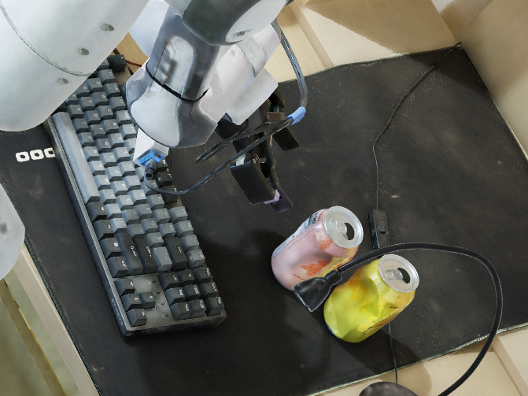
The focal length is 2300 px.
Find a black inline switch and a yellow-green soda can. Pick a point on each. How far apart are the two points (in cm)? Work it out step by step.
Black inline switch: at (377, 217), depth ≈ 283.5 cm
Yellow-green soda can: at (352, 317), depth ≈ 267.9 cm
Gap across the image ≈ 11.8 cm
Depth gap = 283.5 − 267.9 = 15.6 cm
Total distance = √(gap across the image² + depth gap²) = √(11.8² + 15.6²) = 19.6 cm
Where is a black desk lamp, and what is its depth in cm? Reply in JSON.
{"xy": [485, 349], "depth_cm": 254.1}
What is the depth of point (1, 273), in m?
2.003
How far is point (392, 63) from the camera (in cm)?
300.8
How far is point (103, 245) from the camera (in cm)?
256.4
